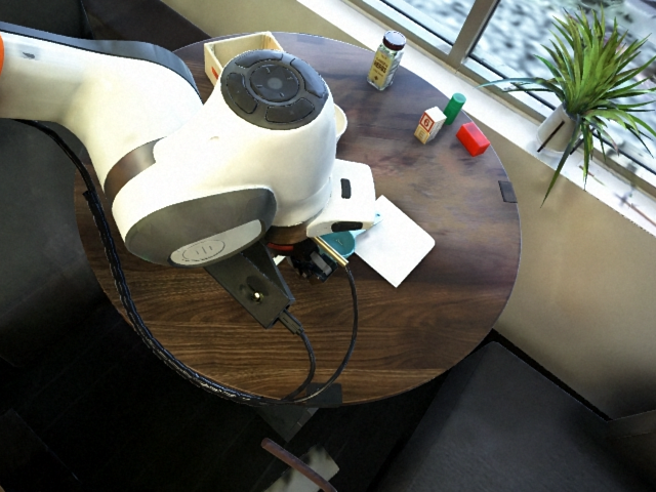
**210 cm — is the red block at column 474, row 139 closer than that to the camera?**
yes

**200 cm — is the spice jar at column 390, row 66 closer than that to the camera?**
yes

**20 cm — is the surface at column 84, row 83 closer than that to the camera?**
no

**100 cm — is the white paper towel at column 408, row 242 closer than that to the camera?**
yes

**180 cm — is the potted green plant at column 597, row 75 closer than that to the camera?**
yes

